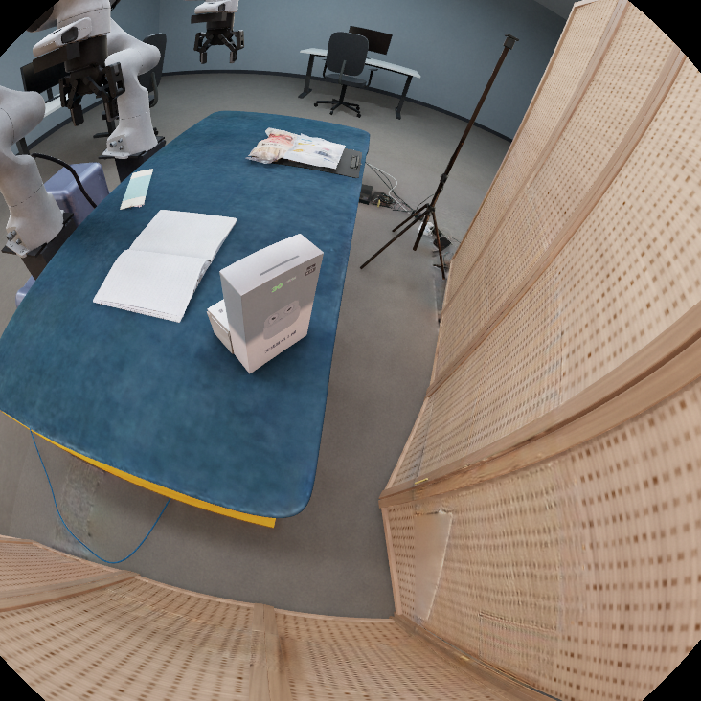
The tripod at (430, 207) — depth in centimetres? Number only.
148.9
What depth would a depth sensor at the camera report for the open notebook at (154, 281) in centimetres? Number only.
49.9
what depth is the green cream strip at (142, 181) at
Measure in centimetres. Number only.
66.8
Is the tall white box at (260, 327) in front of the dark grey clipboard at (349, 168), as seen from the camera?
Yes.
How far would I have to move to get from the dark grey clipboard at (349, 168) to the tripod at (430, 207) in a straight line in centimetres? Number only.
76.5
For this image, is the camera closer to the surface at (282, 164) or not, when compared with the surface at (85, 406)?
No.
Tell me the distance between the camera and the surface at (623, 175). Measure in centimetres. Number only.
38.4
Find the depth of the surface at (579, 379). Measure in centimetres. Number only.
36.6
